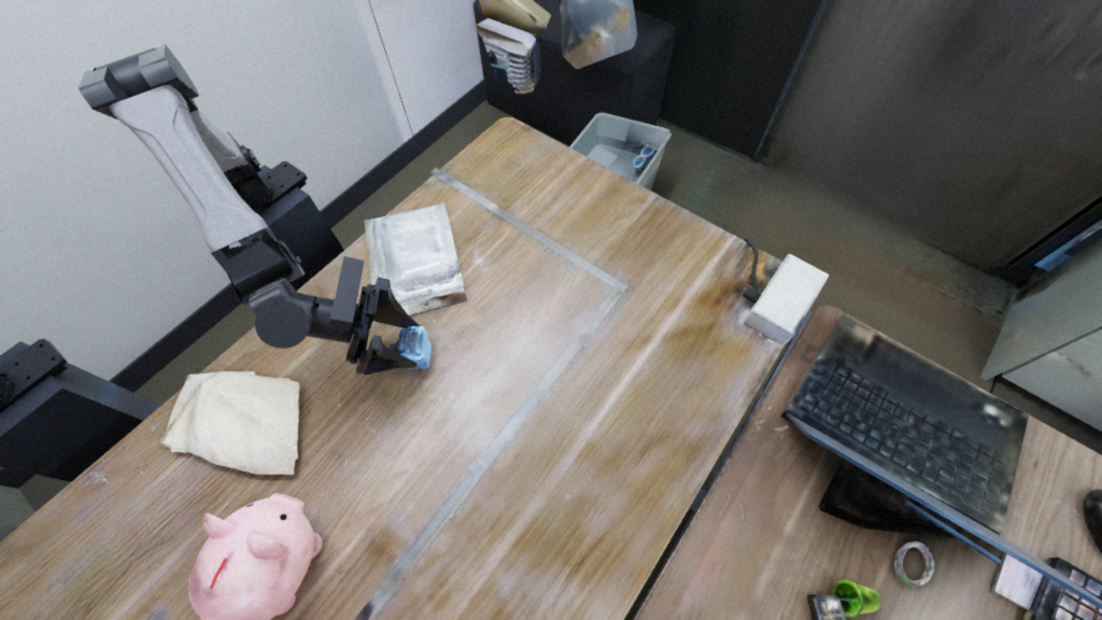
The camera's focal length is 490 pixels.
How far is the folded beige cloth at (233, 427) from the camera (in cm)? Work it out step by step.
Actual span ≈ 14.5 cm
Opposite edges: (225, 466), (245, 371)
Span in the image = √((245 − 225)² + (466 − 371)²) = 97 px
Depth = focal length × actual span / span in the image = 490 × 14.5 / 97 = 73.2 cm
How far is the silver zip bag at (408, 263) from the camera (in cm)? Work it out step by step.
Actual span ≈ 15.5 cm
Opposite edges: (370, 272), (456, 252)
Span in the image = √((456 − 370)² + (272 − 252)²) = 88 px
Depth = focal length × actual span / span in the image = 490 × 15.5 / 88 = 86.3 cm
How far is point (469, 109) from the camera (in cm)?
235.1
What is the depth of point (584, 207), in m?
0.950
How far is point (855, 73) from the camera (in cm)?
173.8
